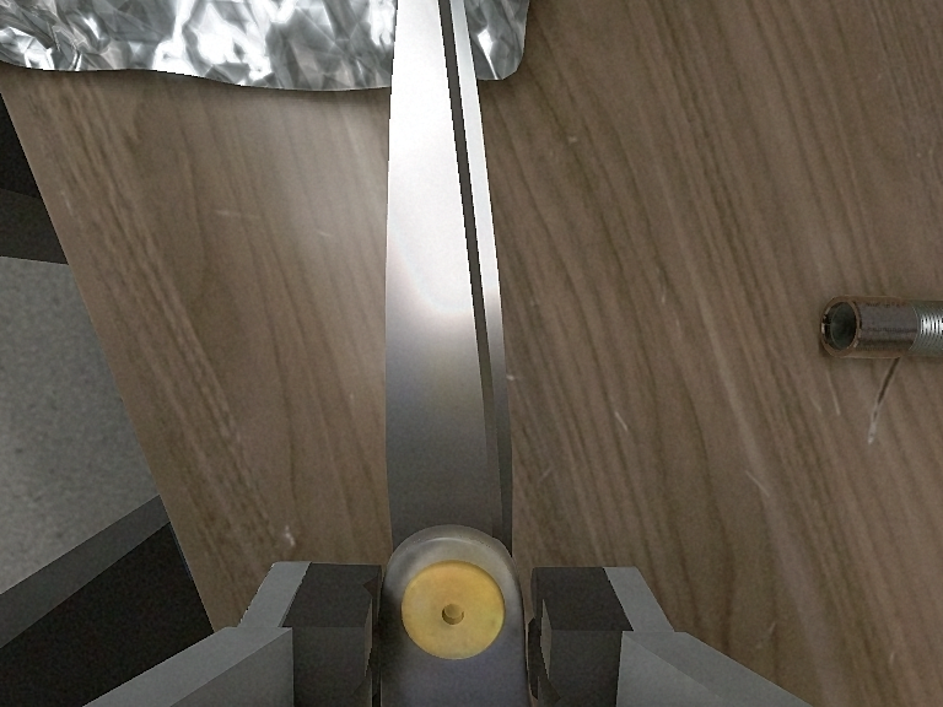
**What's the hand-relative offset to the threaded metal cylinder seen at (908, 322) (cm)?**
16.0 cm to the right / 2.6 cm up / 12.5 cm forward

